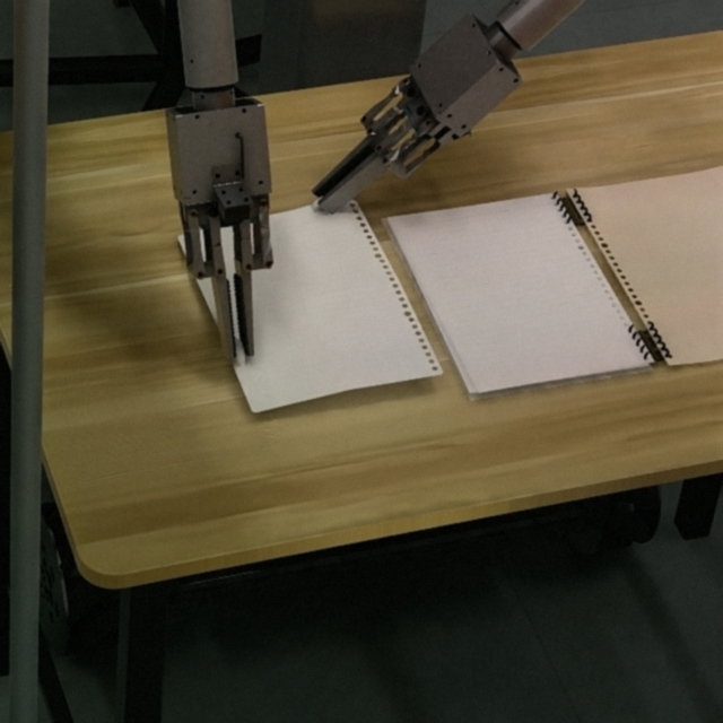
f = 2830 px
is the white refill sheet located at x=449, y=343 closer than 2 m to the camera
nope

How far is the white refill sheet located at x=449, y=343 to the spot at x=406, y=159?
roughly 0.20 m

Is it the case that the spot at x=460, y=235 is closer to the camera than the spot at x=603, y=574?
yep

